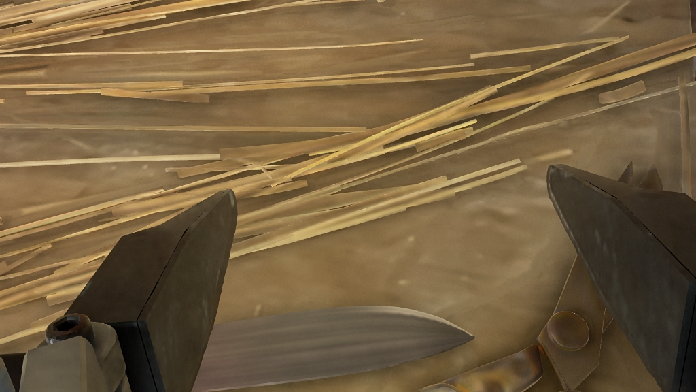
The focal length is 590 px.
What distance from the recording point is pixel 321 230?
248 mm

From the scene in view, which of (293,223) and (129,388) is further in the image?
(293,223)

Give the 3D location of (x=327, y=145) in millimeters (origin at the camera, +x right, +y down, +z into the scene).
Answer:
(-9, -22, 267)

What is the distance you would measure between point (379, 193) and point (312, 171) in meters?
0.03

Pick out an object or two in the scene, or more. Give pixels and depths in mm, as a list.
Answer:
- knife [351, 335]: 223 mm
- thin pale wooden stick [116, 158]: 272 mm

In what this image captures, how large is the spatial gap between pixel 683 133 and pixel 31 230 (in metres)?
0.28

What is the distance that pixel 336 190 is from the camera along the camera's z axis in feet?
0.84

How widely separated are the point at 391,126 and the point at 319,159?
36mm

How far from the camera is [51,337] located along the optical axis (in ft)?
0.23

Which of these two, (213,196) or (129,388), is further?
(213,196)

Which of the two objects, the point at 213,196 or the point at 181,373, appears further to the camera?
the point at 213,196

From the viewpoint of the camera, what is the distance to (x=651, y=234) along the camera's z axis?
8.9cm

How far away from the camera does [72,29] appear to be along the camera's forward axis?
0.31 m

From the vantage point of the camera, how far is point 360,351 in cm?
21.9

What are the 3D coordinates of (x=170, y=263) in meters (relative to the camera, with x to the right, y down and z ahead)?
(-0.028, 0.011, 0.093)

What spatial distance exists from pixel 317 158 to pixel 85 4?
6.52 inches

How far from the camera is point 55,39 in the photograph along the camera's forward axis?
1.027ft

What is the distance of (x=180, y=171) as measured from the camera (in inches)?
10.50
